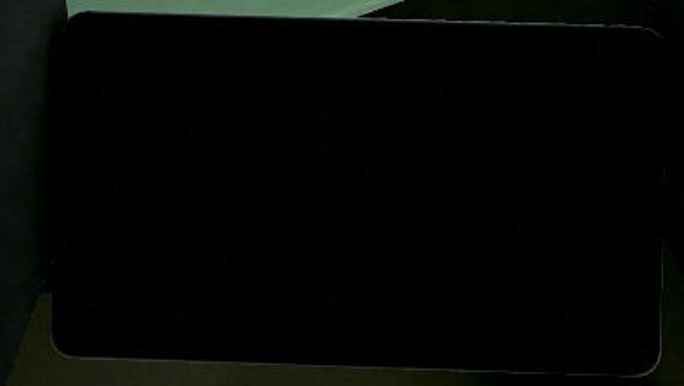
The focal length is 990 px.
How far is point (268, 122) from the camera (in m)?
0.07
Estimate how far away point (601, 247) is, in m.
0.07
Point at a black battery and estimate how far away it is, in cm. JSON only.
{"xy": [368, 155], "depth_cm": 7.1}
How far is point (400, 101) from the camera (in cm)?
7.1
